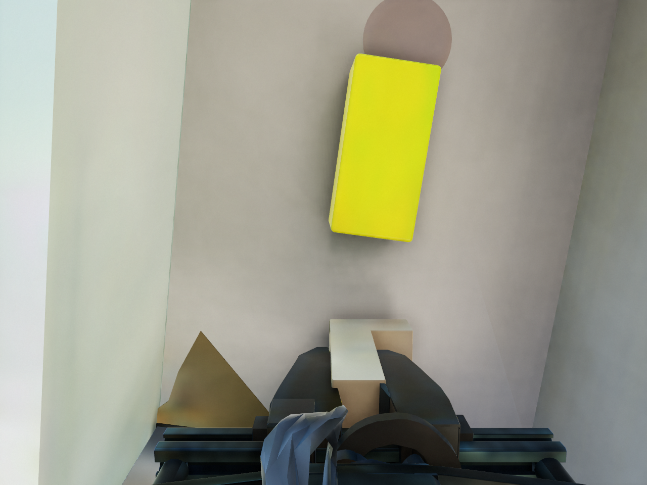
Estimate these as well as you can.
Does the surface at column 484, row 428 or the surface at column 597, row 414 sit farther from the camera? The surface at column 597, row 414.
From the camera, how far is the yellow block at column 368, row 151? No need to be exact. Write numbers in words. Six inches.
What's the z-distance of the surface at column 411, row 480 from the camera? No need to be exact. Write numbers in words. Four inches.
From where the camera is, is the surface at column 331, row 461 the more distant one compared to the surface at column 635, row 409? Nope.
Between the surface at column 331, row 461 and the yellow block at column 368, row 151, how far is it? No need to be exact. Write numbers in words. Four inches.
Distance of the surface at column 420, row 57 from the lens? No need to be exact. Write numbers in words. Seven inches.
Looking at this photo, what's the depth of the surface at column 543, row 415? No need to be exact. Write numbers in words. Eight inches.
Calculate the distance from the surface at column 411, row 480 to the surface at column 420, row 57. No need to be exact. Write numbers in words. Six inches.
